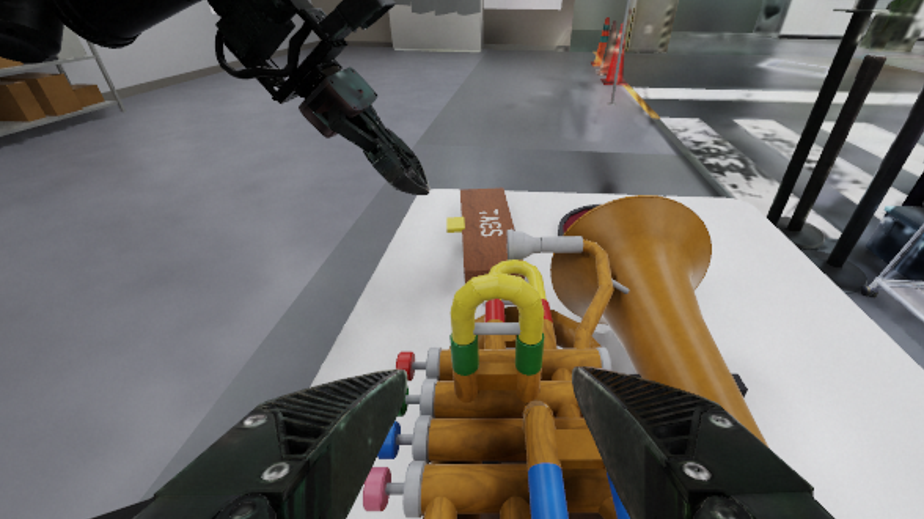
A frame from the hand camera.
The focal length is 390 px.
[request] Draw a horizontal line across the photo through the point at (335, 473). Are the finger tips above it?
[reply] yes
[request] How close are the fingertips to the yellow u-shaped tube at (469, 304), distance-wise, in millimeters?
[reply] approx. 33 mm
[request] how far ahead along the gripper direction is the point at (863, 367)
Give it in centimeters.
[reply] approx. 23.0 cm
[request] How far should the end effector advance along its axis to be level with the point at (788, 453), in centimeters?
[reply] approx. 15.4 cm
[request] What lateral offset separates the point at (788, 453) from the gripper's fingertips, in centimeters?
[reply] right 24.4 cm
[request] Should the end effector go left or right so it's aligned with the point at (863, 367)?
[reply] right
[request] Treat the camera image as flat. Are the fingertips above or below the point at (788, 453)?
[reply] above
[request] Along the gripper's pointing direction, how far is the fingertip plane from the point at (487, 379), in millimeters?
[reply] approx. 50 mm
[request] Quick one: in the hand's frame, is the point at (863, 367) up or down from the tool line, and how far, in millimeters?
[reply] down 92 mm
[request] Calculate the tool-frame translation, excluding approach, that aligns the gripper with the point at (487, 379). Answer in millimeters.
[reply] left 2 mm, down 26 mm
